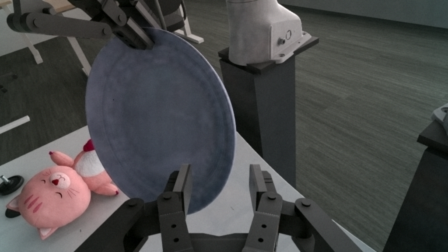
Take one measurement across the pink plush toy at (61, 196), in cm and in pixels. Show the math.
Physical size ~ 11.0 cm
Edge pixels: (45, 168), (75, 218)
Size in the image = sqrt((75 - 45)**2 + (218 - 168)**2) = 58 px
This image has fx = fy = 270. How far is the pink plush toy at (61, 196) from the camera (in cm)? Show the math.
Depth = focal length * physical size / size in the image = 270 * 11.0 / 58 = 51.2 cm
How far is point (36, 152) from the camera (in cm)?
72.8
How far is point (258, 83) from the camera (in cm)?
64.2
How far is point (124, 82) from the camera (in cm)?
30.3
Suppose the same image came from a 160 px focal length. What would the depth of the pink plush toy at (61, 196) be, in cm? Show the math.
Depth = focal length * physical size / size in the image = 160 * 11.0 / 58 = 30.3 cm
